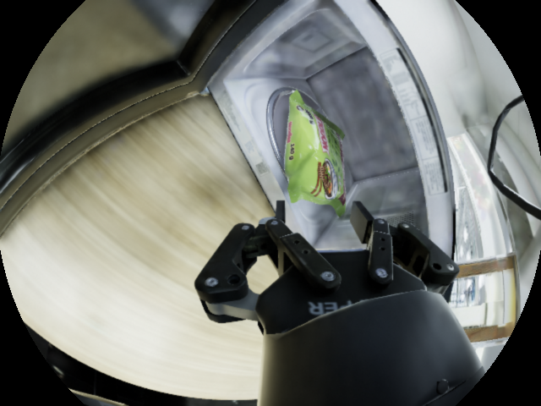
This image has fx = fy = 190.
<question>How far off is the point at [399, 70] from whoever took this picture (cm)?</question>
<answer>10.3 cm.</answer>
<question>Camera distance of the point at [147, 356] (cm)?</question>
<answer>13.9 cm.</answer>
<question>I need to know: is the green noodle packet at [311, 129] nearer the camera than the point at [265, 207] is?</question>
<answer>Yes.</answer>
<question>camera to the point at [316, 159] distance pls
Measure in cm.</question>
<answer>24.2 cm.</answer>
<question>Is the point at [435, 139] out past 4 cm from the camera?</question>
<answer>Yes.</answer>
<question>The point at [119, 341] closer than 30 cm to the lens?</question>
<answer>Yes.</answer>
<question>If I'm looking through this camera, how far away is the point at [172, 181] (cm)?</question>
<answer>20.9 cm.</answer>
